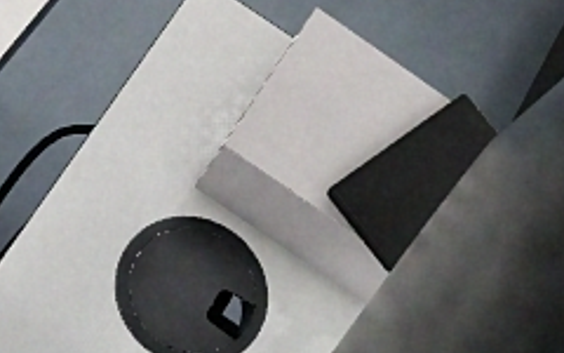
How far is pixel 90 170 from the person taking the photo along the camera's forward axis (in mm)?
826

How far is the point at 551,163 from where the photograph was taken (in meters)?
0.462

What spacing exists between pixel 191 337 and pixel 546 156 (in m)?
0.367

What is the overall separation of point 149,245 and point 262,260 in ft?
0.227

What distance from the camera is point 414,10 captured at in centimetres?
195.8

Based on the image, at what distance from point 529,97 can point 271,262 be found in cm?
112.6

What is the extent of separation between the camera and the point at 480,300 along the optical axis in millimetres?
406

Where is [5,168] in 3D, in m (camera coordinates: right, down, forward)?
(-0.323, -0.010, 1.664)

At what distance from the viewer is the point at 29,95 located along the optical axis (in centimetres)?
171.1

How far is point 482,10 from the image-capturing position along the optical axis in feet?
6.559

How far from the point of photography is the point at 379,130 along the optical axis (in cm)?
82.8

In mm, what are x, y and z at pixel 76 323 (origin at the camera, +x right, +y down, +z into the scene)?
(-114, 81, 788)

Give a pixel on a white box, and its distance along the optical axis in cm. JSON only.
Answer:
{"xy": [351, 83], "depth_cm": 83.4}

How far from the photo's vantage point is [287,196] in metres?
0.800

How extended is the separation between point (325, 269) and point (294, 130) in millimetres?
90
